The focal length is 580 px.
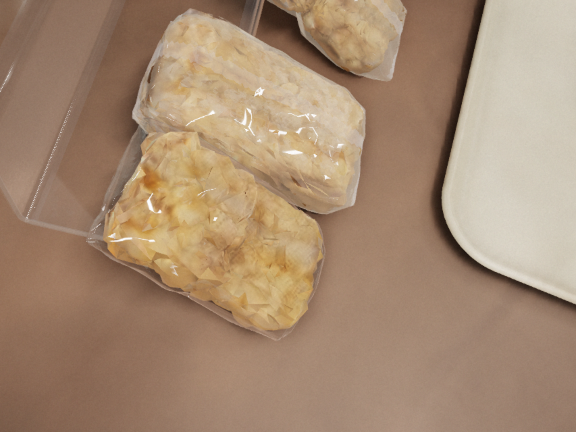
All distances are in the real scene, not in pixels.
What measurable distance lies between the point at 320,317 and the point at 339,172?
7.4 cm

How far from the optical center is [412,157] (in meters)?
0.340

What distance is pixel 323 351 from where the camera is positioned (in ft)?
0.925

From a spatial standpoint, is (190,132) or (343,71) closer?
(190,132)

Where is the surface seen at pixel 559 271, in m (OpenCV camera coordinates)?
(0.152, 0.031, 0.326)

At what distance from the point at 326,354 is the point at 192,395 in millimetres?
67

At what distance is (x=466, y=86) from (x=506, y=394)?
181mm

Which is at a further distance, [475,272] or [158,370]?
[475,272]

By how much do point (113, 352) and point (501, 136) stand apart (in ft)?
0.841

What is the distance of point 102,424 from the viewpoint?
0.249 m

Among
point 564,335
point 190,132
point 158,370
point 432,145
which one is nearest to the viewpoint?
point 190,132

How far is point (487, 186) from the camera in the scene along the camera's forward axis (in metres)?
0.340

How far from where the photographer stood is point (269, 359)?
27.5cm

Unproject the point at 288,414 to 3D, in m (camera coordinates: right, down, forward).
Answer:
(0.000, 0.091, 0.266)

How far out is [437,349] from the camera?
0.294m

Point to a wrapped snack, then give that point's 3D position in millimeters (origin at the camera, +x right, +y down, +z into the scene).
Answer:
[254, 235], at (-14, 9, 250)

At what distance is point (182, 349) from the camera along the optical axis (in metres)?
0.268

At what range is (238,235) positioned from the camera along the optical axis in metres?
0.242
